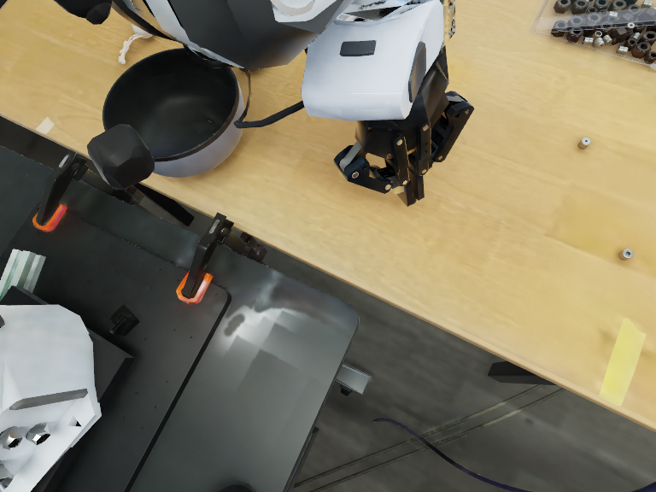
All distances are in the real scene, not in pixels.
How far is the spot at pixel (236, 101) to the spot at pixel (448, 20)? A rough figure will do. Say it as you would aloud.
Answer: thirty-one centimetres
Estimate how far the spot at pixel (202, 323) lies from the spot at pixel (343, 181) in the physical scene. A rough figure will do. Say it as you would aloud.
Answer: twenty-five centimetres
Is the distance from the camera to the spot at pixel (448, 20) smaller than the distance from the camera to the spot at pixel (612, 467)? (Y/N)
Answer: Y
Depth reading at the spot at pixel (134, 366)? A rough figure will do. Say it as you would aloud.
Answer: forty-four centimetres
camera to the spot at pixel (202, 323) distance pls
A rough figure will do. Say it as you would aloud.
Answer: forty-five centimetres
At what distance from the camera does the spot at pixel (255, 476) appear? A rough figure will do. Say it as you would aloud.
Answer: forty centimetres
